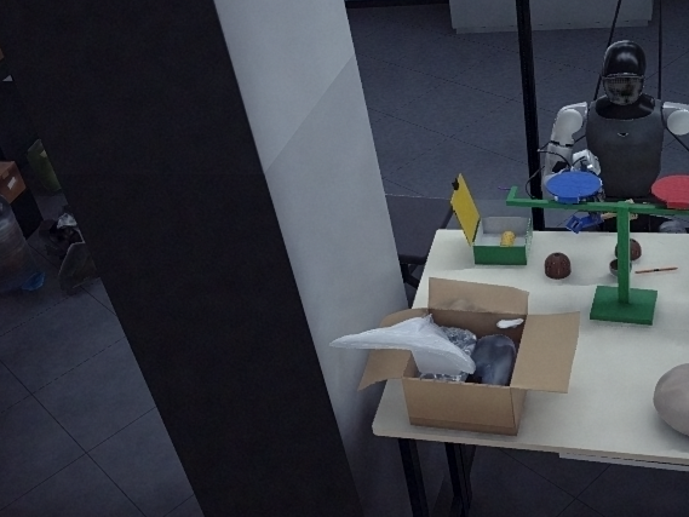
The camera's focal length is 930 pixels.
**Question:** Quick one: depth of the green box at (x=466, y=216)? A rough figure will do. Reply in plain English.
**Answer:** 2.6 m, roughly.

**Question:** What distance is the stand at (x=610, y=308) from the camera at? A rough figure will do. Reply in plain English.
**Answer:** Somewhere near 2.3 m.

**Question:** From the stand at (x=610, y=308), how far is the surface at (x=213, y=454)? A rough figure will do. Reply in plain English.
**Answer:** Estimated: 1.1 m.

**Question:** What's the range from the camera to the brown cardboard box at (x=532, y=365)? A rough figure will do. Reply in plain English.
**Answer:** The depth is 2.0 m.

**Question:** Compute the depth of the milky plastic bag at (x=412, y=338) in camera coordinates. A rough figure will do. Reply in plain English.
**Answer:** Maybe 2.0 m.

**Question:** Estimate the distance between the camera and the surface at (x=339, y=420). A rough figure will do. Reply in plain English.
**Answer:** 2.2 m.

